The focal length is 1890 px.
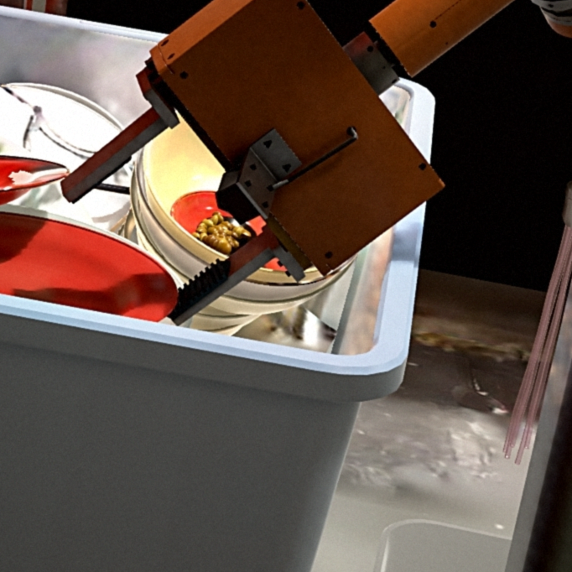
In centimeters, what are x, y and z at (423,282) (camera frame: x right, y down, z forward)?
(13.7, -0.4, 186.9)

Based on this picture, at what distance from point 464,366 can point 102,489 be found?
2.426 ft

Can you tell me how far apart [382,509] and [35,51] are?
1.437ft

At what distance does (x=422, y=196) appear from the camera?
1074 mm

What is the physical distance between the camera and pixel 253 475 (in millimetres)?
985

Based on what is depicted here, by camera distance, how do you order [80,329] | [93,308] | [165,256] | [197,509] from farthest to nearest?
[165,256], [93,308], [197,509], [80,329]

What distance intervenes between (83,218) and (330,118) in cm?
28.3

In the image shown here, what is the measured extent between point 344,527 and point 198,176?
28.1 centimetres

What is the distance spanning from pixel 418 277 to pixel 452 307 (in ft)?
0.237

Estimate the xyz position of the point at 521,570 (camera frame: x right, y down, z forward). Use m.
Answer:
(0.093, 0.112, 0.745)

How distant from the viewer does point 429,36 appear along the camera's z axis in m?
1.038

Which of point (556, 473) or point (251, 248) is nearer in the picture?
point (556, 473)

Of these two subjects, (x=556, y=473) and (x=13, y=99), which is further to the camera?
(x=13, y=99)

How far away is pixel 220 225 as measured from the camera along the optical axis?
134.9cm

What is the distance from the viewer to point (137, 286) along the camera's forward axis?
1.091m

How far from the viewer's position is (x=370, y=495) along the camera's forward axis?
56.77 inches

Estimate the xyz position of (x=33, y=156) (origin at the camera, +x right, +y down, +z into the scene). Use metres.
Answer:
(-0.168, -0.086, 1.258)

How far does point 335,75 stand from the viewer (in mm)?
1036

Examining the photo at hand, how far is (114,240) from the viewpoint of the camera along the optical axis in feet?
3.752

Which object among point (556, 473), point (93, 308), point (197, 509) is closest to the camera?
point (556, 473)

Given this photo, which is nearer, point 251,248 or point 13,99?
point 251,248

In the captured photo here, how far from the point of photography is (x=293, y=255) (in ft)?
3.539

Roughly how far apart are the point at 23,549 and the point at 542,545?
0.387 m
